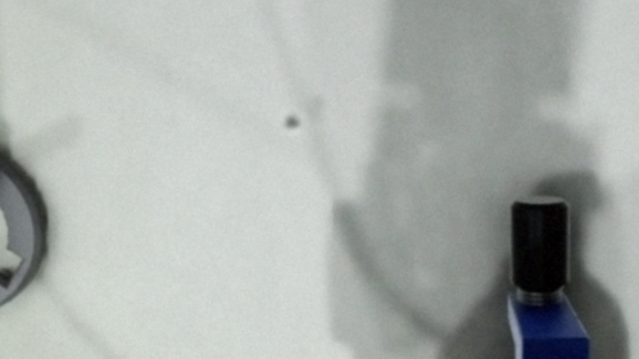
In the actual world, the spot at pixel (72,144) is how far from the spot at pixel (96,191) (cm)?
1.5
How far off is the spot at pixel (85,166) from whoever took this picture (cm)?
21.8
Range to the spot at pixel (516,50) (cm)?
19.0
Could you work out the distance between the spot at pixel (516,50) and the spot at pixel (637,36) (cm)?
3.4
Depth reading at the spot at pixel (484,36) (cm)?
19.2
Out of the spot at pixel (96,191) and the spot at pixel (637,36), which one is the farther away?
spot at pixel (96,191)
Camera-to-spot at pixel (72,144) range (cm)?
21.8
